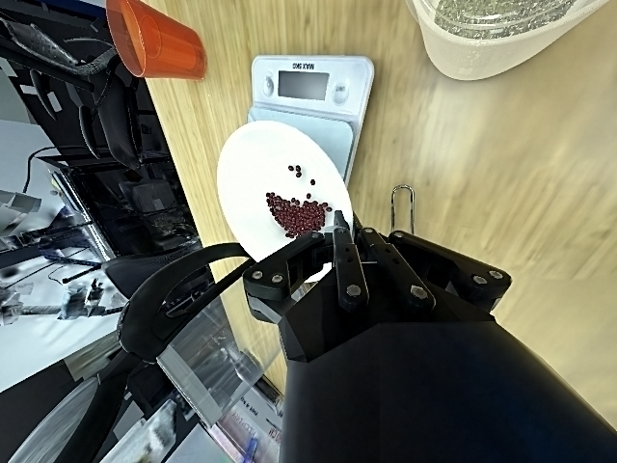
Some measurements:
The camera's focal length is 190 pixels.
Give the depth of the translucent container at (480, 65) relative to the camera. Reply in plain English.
Depth: 103 mm.
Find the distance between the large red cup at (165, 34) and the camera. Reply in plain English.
It's about 221 mm away.
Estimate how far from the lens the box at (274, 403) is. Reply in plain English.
Roughly 722 mm from the viewpoint.
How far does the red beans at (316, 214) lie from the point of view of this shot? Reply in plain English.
Approximately 202 mm.
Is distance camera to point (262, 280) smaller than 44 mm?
no
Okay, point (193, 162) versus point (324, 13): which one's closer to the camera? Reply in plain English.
Point (324, 13), by the look of it.
